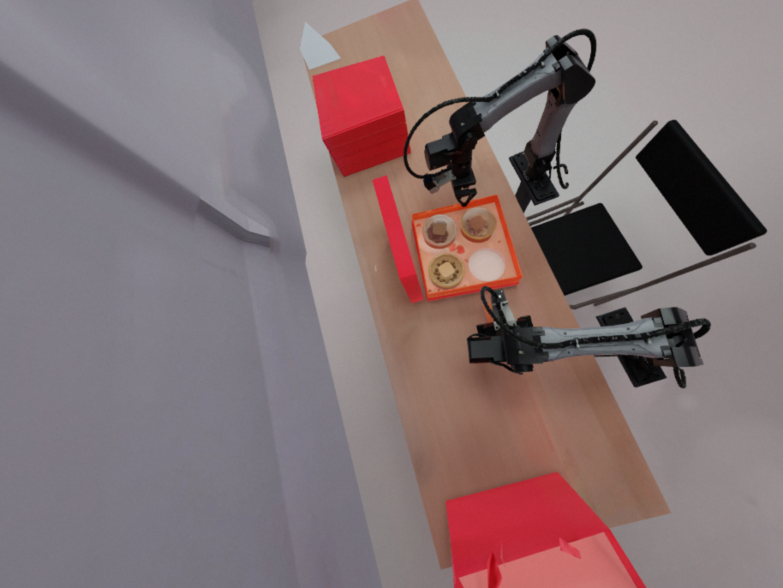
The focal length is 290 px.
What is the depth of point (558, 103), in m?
0.684
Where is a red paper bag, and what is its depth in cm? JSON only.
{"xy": [570, 582], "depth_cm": 55.7}
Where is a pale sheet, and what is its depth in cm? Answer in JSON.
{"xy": [313, 50], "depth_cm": 137.5}
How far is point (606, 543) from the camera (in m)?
0.559
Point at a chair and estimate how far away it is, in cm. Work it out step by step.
Location: (688, 187)
Edges: (651, 139), (738, 244)
Apparent span = sqrt((738 - 651)^2 + (244 - 139)^2) = 136 px
Real span ≈ 43.1 cm
Distance = focal length * real span / apparent span = 290 * 43.1 / 136 = 91.9 cm
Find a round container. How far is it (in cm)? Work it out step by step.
Location: (473, 226)
Edges: (460, 223), (496, 223)
Apparent span = 496 - 460 = 36 px
Real span ≈ 11.2 cm
Distance = focal length * real span / apparent span = 290 * 11.2 / 36 = 90.2 cm
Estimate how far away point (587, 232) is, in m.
1.277
